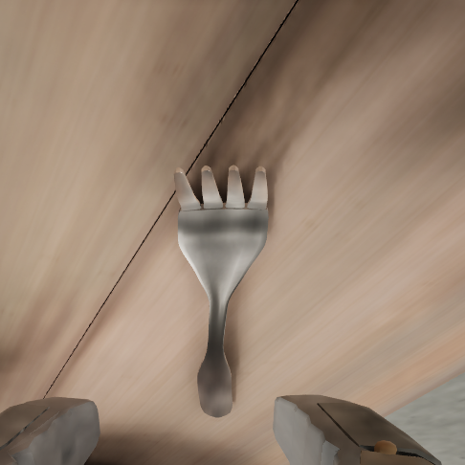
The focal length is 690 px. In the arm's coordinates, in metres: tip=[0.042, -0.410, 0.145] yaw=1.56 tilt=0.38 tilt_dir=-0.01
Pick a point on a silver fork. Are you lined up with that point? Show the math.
Silver fork: pixel (204, 229)
Spot straight below the gripper: (195, 204)
Offset right in the picture ~ 0.002 m
Offset up in the picture ~ -0.018 m
Picture right, in the arm's axes = (cos(yaw), sin(yaw)) = (cos(1.56), sin(1.56)) = (0.011, 1.000)
Picture up, in the arm's axes = (-sin(yaw), cos(yaw)) = (-1.000, 0.011)
Move = offset right * picture right + offset up * picture up = 0.002 * (0.011, 1.000) + (-0.018) * (-1.000, 0.011) = (0.018, 0.002) m
Goal = tip + move = (0.042, -0.410) + (0.018, 0.002) = (0.060, -0.408) m
Distance to move = sqrt(0.018**2 + 0.002**2) = 0.018 m
Lined up (within 0.02 m)? 0.018 < 0.02, so yes
